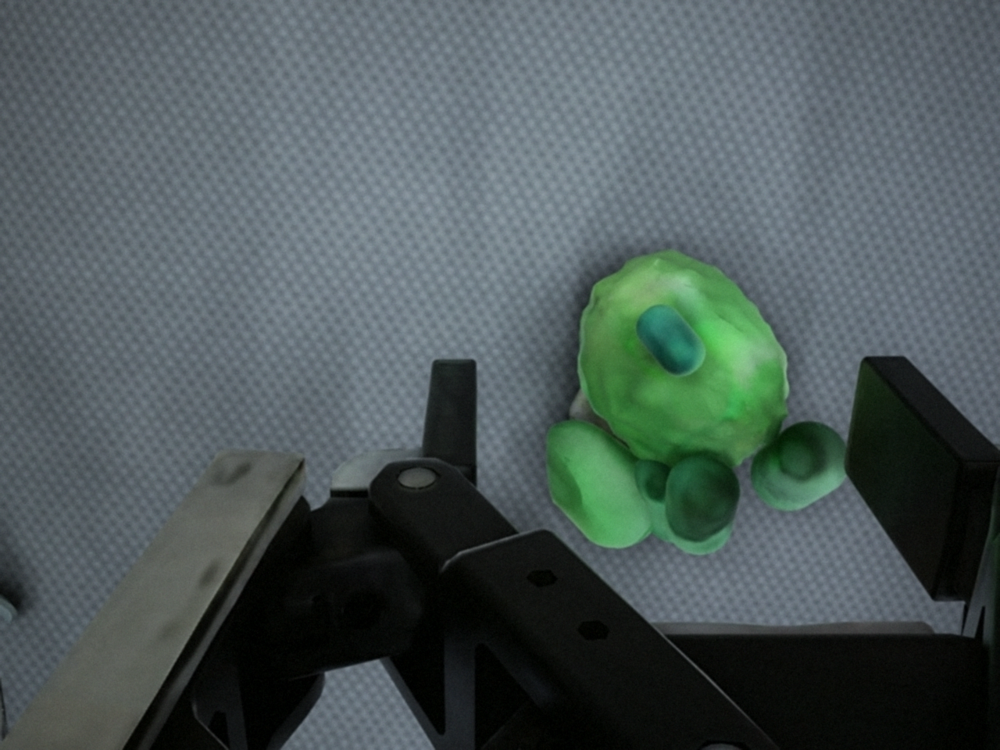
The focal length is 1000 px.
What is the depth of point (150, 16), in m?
0.193
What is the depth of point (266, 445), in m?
0.211
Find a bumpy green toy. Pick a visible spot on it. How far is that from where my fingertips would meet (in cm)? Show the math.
Where the fingertips would meet: pixel (658, 394), depth ≈ 17.3 cm
Bumpy green toy: pixel (703, 369), depth ≈ 17.6 cm
Forward = object depth - fingertip depth = 17.6 - 17.3 = 0.3 cm
Right of the fingertips ≈ 0.8 cm
Down from the fingertips ≈ -0.4 cm
Distance = √(forward² + right² + down²) = √(0.3² + 0.8² + (-0.4)²) = 0.9 cm
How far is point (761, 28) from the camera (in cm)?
19.7
